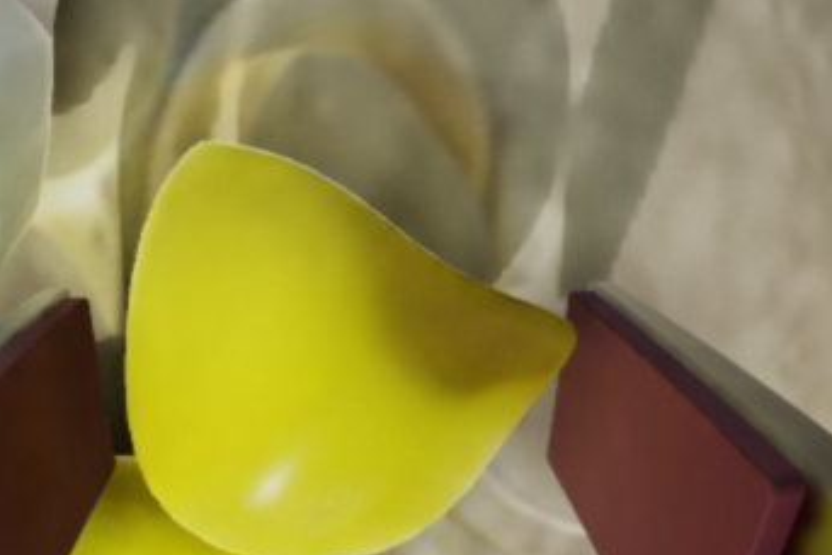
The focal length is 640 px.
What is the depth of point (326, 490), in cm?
5.2
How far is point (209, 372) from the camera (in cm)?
5.1
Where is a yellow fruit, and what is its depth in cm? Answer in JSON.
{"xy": [248, 270], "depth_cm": 4.9}
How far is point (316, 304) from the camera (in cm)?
4.7
